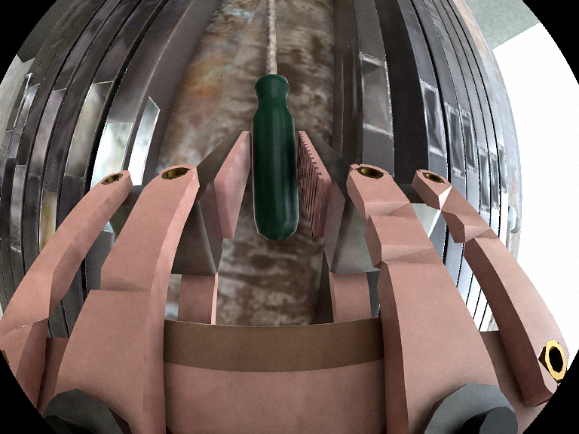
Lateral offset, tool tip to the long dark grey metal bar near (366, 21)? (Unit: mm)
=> 59 to the right
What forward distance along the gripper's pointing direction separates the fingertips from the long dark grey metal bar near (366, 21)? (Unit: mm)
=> 41
